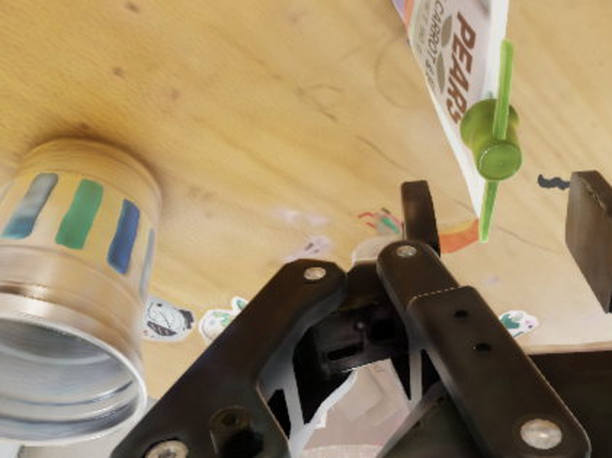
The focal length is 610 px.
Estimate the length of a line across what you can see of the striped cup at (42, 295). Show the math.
Actual span ≈ 14.5 cm
Edge pixels: (30, 446), (55, 136)
Span in the image = √((55 − 30)² + (446 − 136)²) = 311 px
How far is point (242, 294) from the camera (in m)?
0.397
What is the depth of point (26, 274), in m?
0.231
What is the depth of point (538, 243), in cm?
38.0
